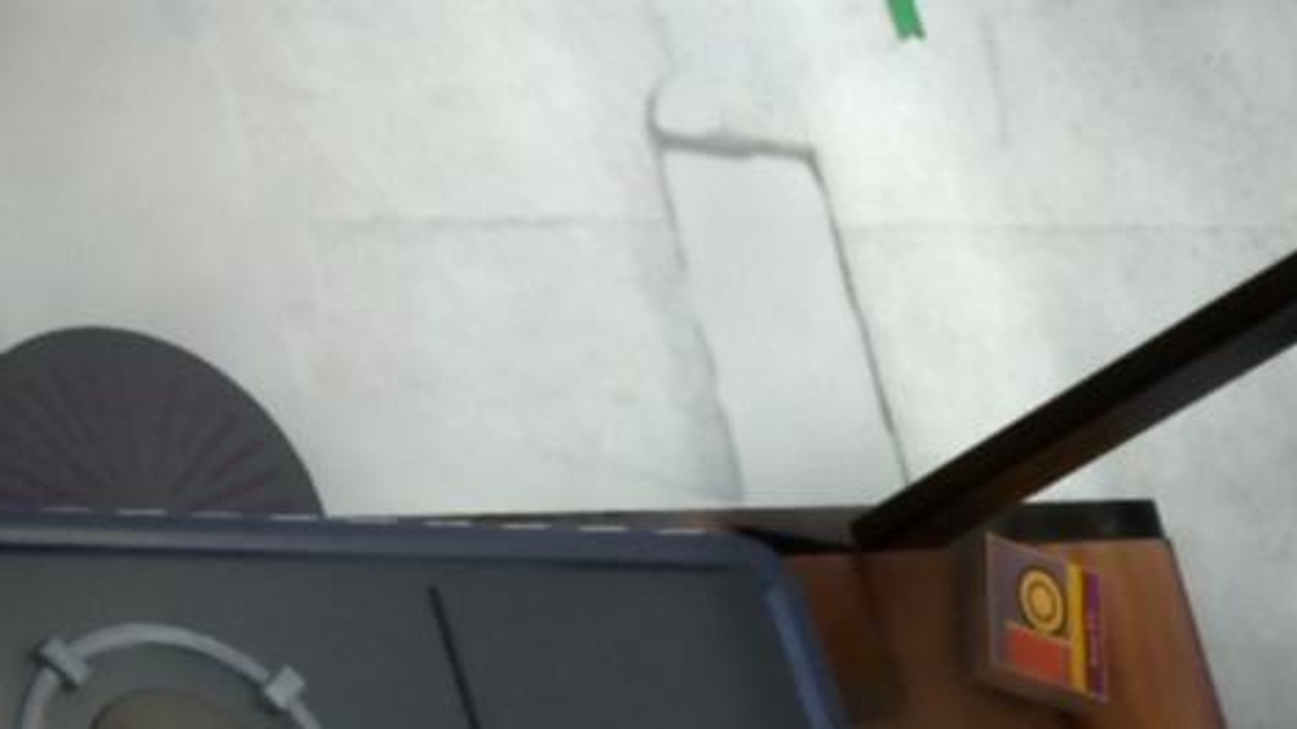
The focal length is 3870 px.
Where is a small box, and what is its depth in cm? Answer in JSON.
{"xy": [1033, 608], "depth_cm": 214.9}
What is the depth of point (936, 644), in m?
2.13
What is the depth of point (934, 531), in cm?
211.8
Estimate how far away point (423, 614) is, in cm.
153.9
